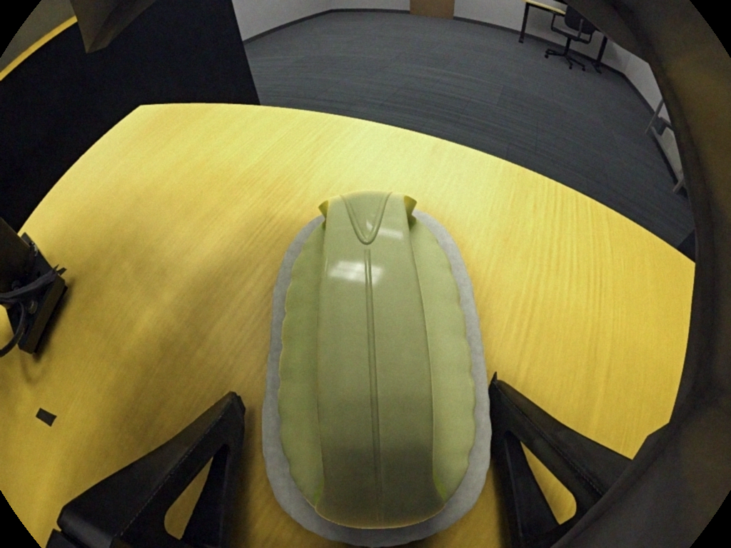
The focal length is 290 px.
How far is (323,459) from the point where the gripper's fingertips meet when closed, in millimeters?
39

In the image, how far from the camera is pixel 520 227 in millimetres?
148

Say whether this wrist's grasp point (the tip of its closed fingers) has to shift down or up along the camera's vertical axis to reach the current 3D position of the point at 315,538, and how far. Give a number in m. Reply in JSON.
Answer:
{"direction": "down", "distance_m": 0.054}

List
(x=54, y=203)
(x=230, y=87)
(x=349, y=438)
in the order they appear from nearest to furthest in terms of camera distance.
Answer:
(x=349, y=438), (x=54, y=203), (x=230, y=87)

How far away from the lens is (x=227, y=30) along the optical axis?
833 mm

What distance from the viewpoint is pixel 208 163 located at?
0.652 ft

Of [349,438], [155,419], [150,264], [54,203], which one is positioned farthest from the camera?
[54,203]

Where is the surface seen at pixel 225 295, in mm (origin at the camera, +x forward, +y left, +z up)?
(135, 70, -11)

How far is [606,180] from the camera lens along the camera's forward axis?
49.71 inches

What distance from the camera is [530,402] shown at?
0.08m

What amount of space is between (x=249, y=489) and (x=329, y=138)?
8.58 inches

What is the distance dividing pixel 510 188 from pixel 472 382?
132mm

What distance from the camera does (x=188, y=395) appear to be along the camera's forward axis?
109 millimetres

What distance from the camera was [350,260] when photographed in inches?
2.48

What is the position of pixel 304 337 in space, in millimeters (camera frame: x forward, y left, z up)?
(94, 20, -21)

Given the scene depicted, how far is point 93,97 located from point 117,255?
886 millimetres

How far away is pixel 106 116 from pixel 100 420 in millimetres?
995

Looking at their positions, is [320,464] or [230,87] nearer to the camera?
[320,464]

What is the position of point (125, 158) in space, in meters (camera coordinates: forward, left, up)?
(0.233, 0.270, 0.130)

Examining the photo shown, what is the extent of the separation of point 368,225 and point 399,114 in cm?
181.1

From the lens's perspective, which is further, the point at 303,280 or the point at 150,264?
the point at 150,264

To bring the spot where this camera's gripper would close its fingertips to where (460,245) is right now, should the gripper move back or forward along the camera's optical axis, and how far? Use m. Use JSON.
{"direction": "forward", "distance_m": 0.046}

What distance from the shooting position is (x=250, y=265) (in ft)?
0.47

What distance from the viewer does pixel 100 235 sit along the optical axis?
17.1 centimetres

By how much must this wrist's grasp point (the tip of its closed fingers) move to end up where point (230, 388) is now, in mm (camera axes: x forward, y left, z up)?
(14, 58, -3)

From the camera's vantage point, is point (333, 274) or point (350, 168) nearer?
point (333, 274)
